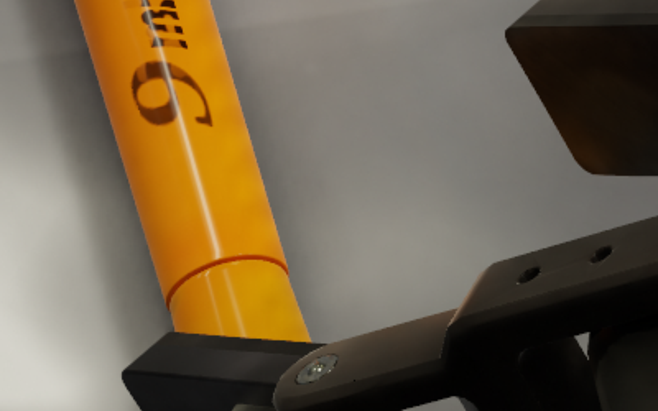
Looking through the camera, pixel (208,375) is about 52.1 centimeters away.
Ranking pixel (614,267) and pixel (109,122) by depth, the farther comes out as pixel (109,122).
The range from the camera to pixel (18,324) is 62.7 centimeters.
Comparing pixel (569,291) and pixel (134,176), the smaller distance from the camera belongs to pixel (569,291).
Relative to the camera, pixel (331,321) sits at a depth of 62.7 centimeters.
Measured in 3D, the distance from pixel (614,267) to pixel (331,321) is 16.0 centimeters.
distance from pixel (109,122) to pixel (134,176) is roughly 2.1 centimeters
